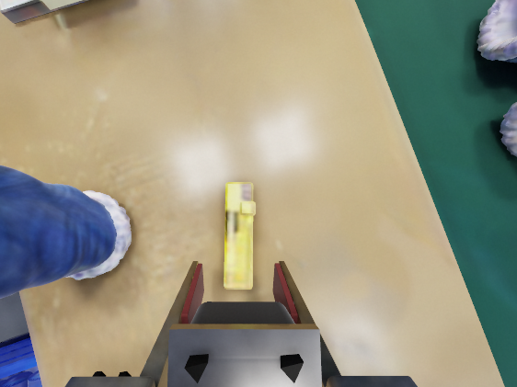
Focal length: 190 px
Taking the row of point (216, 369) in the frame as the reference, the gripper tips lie above it.
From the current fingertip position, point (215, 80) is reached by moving 1 inch to the left, 6 inches up and 4 inches forward.
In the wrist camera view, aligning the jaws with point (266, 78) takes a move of 1 inch to the right and 6 inches up.
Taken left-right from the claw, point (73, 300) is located 6 inches to the left.
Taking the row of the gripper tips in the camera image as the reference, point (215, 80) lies above it.
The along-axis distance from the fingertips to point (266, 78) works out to 4 inches.
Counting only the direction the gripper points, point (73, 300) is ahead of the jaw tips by 1 inch.
